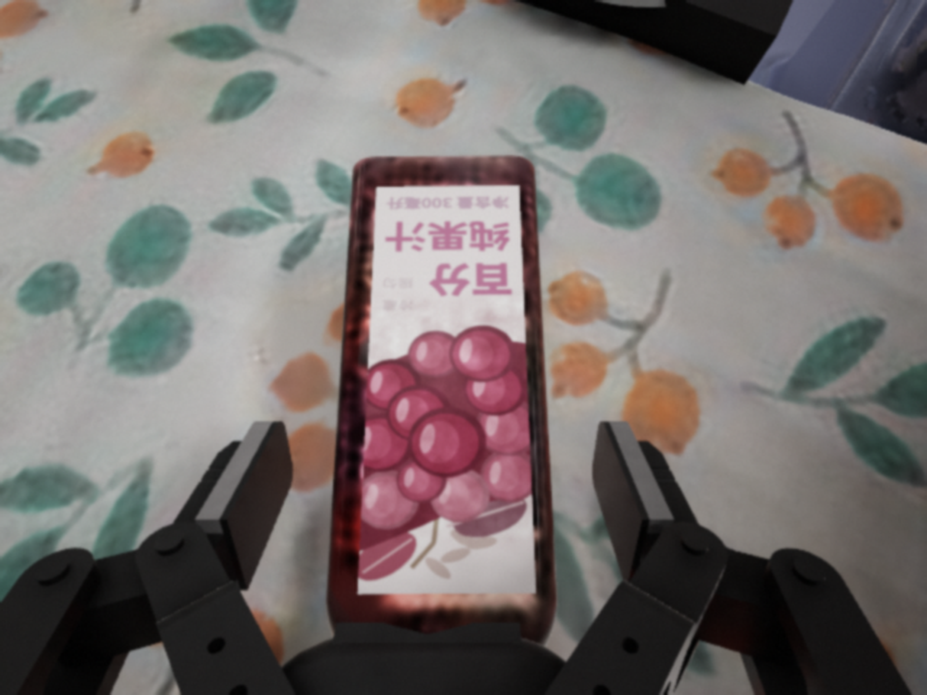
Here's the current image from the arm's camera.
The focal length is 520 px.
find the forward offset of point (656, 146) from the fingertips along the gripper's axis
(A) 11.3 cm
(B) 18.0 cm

A

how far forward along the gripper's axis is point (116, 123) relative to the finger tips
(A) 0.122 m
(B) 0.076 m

A

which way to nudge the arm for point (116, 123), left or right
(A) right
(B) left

B

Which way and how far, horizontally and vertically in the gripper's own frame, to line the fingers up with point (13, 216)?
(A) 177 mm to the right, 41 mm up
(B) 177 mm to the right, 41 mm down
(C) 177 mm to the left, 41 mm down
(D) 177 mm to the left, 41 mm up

D

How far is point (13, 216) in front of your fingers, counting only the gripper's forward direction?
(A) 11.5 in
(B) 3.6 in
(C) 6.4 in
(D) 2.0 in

B

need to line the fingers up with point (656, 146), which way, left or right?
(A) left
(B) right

B

